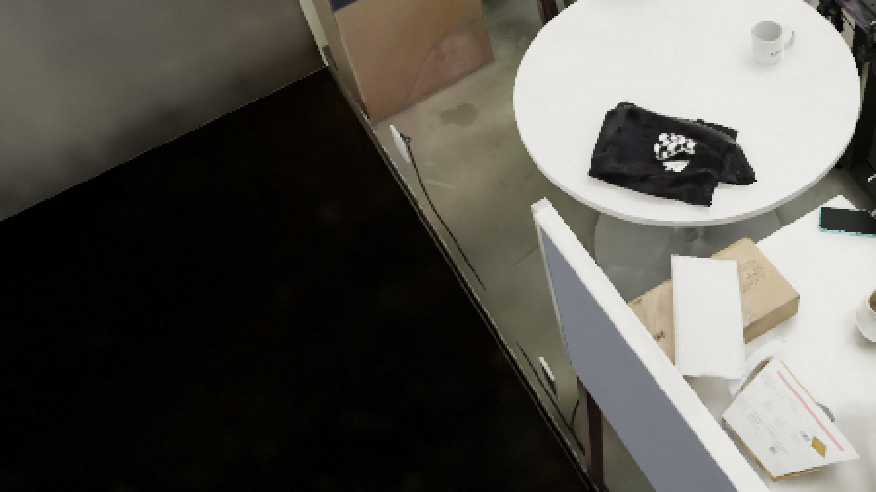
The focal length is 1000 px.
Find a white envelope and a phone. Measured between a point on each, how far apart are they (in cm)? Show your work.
White envelope: pixel (709, 301), depth: about 212.0 cm
Phone: pixel (869, 227), depth: about 228.8 cm
Gap across the image: about 42.2 cm
Depth gap = 228.8 - 212.0 = 16.8 cm
Straight-line distance = sqrt(gap across the image^2 + depth gap^2) = sqrt(42.2^2 + 16.8^2) = 45.4 cm
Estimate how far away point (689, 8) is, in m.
2.871
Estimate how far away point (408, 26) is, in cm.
356.5
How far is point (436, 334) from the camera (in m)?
3.125
